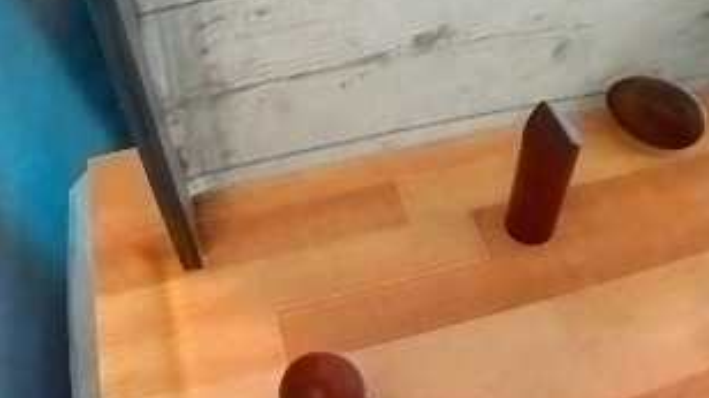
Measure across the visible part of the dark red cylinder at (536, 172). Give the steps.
Actual size ~ 2.6 cm
Edges: (516, 167), (570, 183)
Size in pixels = sqrt((570 - 516)**2 + (183 - 167)**2) = 56 px
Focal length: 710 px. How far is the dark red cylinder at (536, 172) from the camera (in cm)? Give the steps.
Distance from the camera = focal length * actual size / size in pixels = 710 * 2.6 / 56 = 33.0 cm
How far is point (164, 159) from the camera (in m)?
0.28
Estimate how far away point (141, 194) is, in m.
0.36
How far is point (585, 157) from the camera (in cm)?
38.5
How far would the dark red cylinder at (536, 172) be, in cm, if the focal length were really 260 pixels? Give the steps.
Distance from the camera = focal length * actual size / size in pixels = 260 * 2.6 / 56 = 12.1 cm
